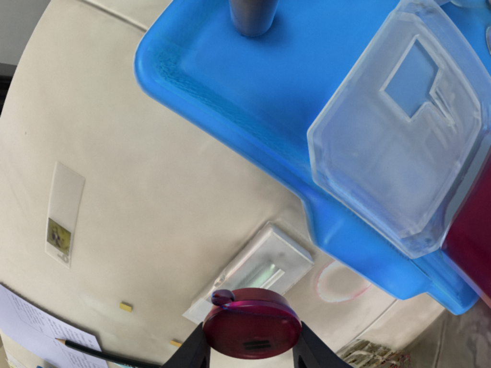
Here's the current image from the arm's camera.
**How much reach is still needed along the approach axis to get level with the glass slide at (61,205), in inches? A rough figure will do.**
2 inches.

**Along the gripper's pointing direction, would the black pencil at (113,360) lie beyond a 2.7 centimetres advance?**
Yep.

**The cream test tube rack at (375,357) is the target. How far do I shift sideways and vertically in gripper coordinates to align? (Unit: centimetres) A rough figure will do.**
11 centimetres to the right, 9 centimetres down.

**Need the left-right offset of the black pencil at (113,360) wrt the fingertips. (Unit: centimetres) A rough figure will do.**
12 centimetres to the left.

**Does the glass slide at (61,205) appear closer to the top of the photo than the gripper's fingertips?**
Yep.

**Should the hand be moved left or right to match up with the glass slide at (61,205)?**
Left.

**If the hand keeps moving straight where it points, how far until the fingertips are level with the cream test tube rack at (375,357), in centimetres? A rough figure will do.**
3 centimetres.

